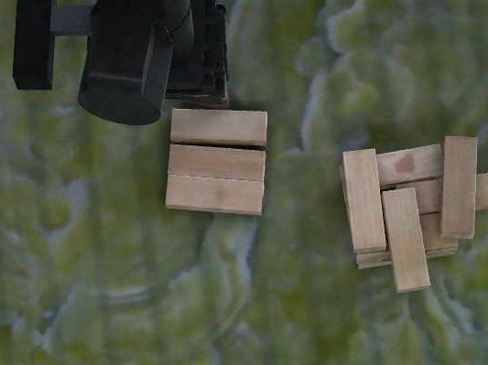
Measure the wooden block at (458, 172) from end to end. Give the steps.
Physical span ≈ 7.7 cm
Edges: (456, 238), (460, 136)
Apparent span = √((460 − 456)² + (238 − 136)²) = 102 px
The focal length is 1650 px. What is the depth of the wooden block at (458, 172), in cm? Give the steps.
Depth = focal length × physical span ÷ apparent span = 1650 × 7.7 ÷ 102 = 124.6 cm
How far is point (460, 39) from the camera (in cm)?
130.9
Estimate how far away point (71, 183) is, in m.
1.305
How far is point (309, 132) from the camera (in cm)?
130.0
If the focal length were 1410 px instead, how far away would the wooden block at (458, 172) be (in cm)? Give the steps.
Depth = focal length × physical span ÷ apparent span = 1410 × 7.7 ÷ 102 = 106.4 cm
